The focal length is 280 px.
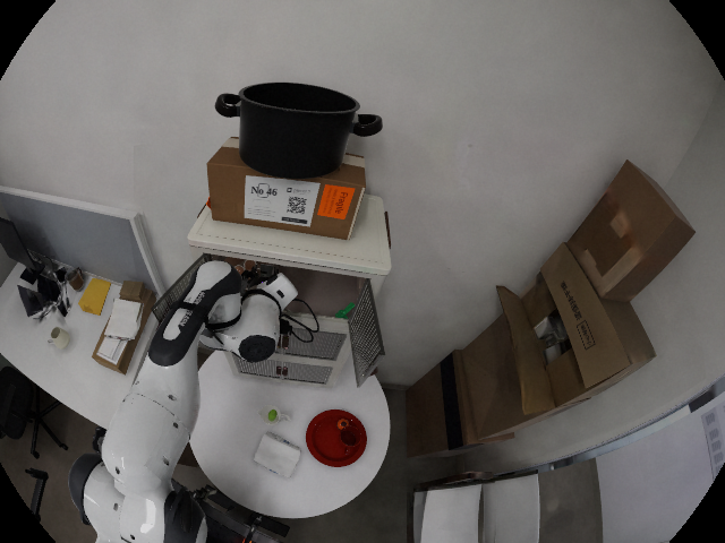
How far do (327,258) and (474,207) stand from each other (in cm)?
53.4

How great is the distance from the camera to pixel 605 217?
67.7 centimetres

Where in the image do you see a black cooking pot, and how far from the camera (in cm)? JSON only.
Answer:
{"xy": [279, 145], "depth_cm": 43.8}

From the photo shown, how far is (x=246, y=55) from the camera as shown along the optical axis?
530 mm

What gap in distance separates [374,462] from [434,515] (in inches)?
19.48

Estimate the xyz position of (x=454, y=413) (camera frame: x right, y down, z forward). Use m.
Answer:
(0.488, 0.751, 1.308)

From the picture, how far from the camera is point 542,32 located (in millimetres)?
423

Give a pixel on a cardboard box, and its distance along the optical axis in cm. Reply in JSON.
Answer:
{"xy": [300, 206], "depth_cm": 57.6}

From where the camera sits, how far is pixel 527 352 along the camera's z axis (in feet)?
2.960

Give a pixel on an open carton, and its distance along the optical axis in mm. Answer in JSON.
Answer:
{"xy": [616, 353], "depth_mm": 567}

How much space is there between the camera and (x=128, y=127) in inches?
24.83

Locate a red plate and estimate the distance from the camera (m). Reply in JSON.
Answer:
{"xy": [325, 424], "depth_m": 1.084}

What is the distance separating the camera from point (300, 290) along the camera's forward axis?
0.870m

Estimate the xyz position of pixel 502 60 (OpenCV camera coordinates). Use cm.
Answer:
(35.2, -53.1, 50.8)

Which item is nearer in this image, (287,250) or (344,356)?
(287,250)

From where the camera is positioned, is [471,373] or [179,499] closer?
[179,499]

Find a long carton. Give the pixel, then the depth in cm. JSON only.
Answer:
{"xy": [127, 355], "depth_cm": 93.8}

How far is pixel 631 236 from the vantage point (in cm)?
57.4

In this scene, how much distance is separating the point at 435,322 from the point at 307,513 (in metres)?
1.048

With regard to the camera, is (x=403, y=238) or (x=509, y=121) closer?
(x=509, y=121)

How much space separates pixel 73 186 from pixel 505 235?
1.881m

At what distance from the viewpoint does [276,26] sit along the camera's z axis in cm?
47.9

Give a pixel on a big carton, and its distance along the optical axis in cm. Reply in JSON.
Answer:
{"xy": [428, 399], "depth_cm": 164.4}
